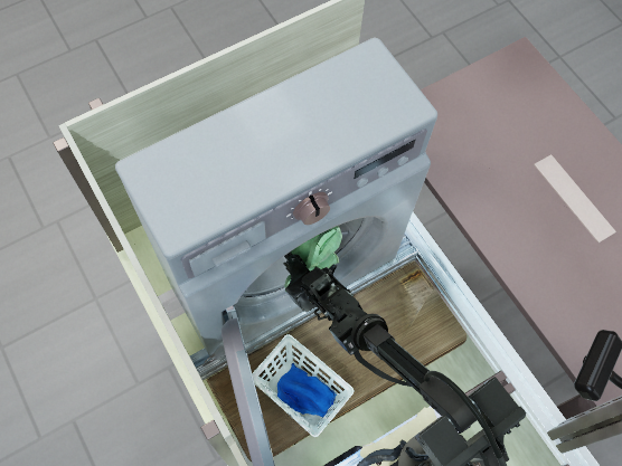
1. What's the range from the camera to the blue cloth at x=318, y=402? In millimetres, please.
1169 millimeters.
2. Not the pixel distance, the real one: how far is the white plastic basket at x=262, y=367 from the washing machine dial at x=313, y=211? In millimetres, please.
408 millimeters.
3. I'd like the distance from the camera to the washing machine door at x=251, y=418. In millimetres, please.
863 millimeters.
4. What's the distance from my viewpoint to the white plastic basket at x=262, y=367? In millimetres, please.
1169 millimeters.
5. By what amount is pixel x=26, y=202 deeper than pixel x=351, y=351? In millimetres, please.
1418 millimeters.
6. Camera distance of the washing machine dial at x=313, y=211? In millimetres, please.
856 millimeters.
